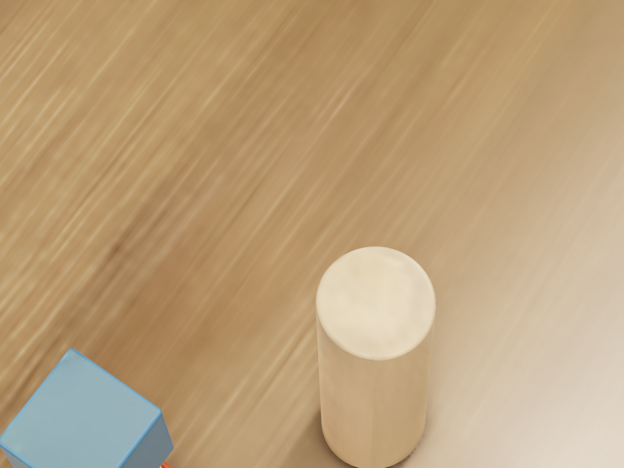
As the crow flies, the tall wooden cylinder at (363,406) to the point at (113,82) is 15.9 cm.
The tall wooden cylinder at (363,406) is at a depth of 44.6 cm.
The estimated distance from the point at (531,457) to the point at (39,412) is 15.9 cm.
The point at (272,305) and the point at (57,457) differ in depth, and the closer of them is the point at (57,457).
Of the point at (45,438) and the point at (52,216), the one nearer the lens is the point at (45,438).
